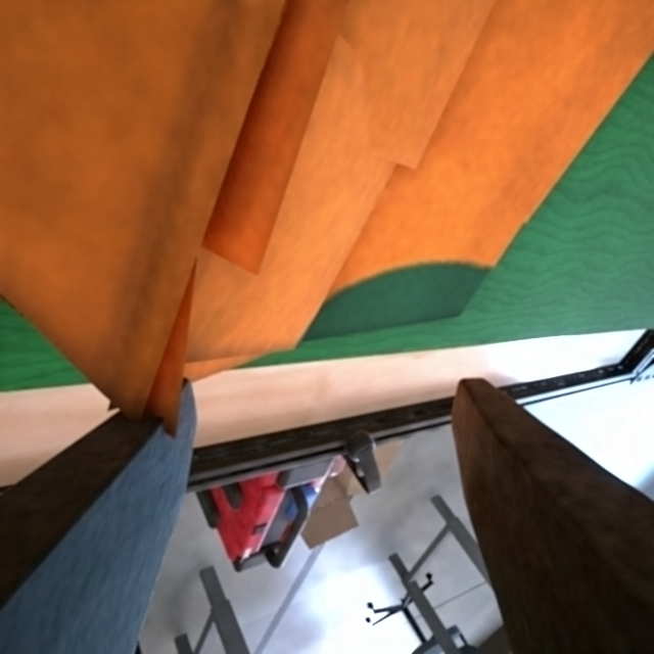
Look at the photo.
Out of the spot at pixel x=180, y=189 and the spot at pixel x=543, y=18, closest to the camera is the spot at pixel x=180, y=189.
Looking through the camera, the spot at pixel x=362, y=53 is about 0.091 m away.
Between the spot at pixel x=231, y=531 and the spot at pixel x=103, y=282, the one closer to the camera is the spot at pixel x=103, y=282.
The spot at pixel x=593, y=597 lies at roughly 0.052 m from the camera.
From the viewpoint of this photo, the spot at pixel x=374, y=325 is 0.187 m away.
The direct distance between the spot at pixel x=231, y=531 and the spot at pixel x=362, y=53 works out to 1.553 m.
